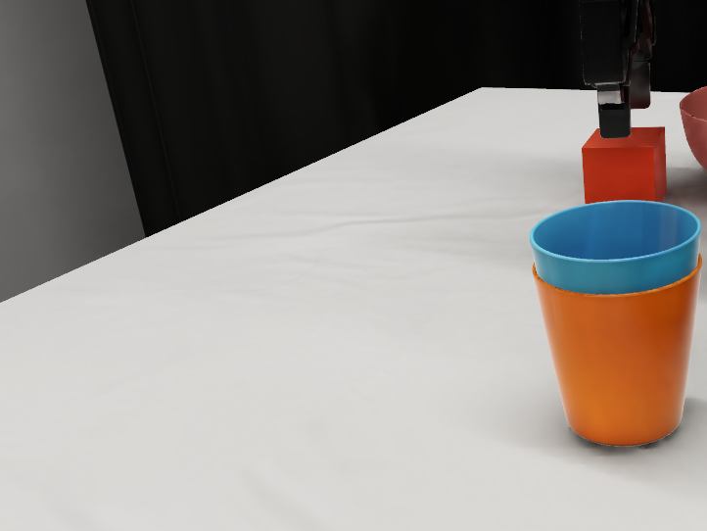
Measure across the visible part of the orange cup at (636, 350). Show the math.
True size ≈ 6.4 cm
Endpoints: (551, 355), (692, 348)
Apparent size = √((692 - 551)² + (355 - 348)²) = 141 px
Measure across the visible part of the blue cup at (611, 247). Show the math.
True size ≈ 7.3 cm
Endpoints: (532, 253), (700, 241)
Apparent size = √((700 - 532)² + (253 - 241)²) = 168 px
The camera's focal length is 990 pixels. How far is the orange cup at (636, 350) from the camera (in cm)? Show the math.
Distance from the camera = focal length × true size / apparent size = 990 × 6.4 / 141 = 44.9 cm
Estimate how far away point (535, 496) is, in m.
0.444
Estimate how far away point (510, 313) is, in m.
0.622
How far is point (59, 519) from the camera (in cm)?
47.4
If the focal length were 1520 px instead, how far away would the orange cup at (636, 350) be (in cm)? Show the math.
Distance from the camera = focal length × true size / apparent size = 1520 × 6.4 / 141 = 69.0 cm
